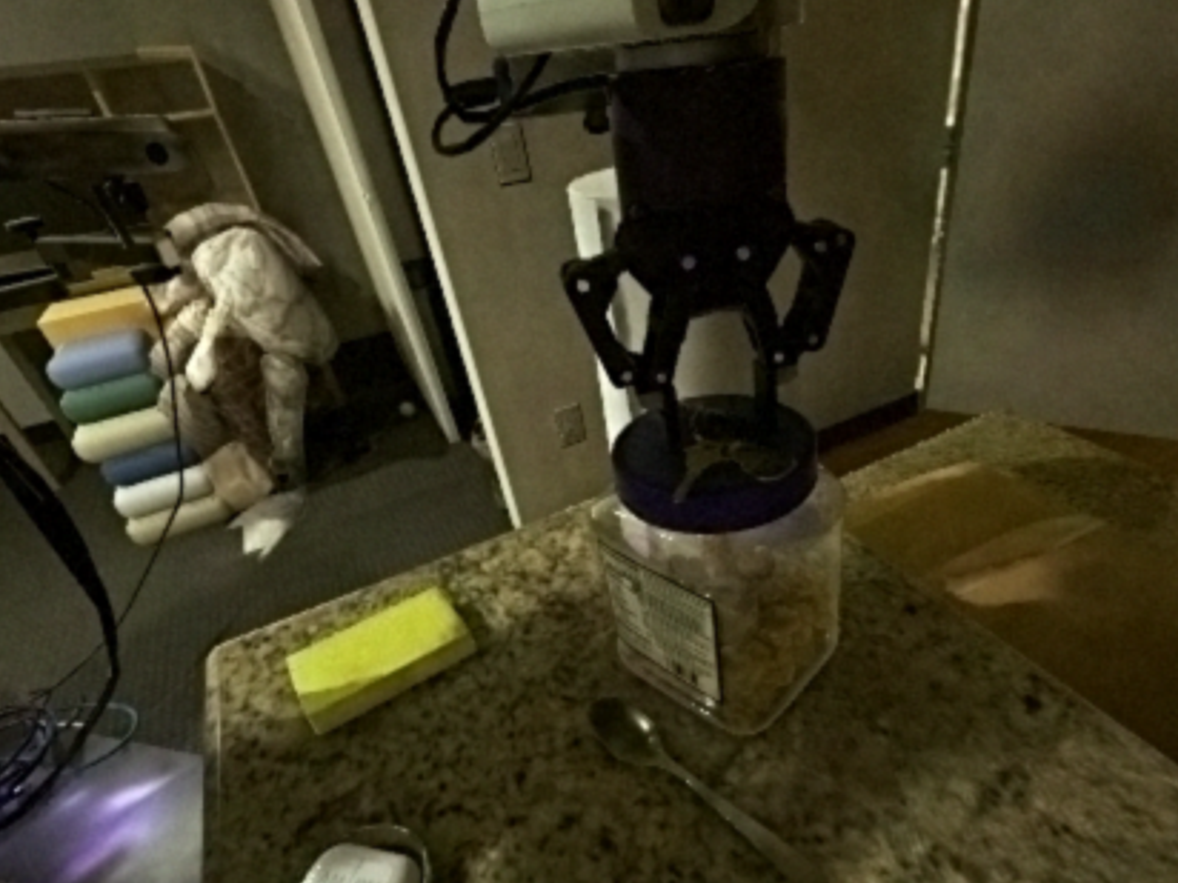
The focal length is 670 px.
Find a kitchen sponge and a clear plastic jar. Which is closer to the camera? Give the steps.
Kitchen sponge: pixel (347, 690), depth ~ 45.4 cm
Clear plastic jar: pixel (681, 612), depth ~ 37.7 cm
Compare the depths: 37.7 < 45.4
Answer: clear plastic jar
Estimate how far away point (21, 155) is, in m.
0.575
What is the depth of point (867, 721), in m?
0.419
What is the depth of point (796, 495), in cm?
34.8
